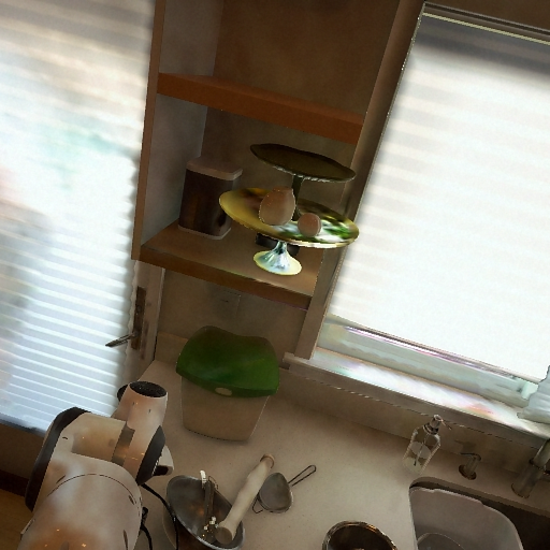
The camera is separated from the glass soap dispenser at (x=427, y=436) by 1224 mm.
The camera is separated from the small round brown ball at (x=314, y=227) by 887 mm.
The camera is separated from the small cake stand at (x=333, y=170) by 954 mm.
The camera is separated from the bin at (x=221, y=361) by 1165 mm.
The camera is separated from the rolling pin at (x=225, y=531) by 902 mm.
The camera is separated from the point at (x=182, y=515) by 981 mm.
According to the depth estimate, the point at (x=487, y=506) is 1253 mm from the camera.
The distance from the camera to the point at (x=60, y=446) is 606 mm.
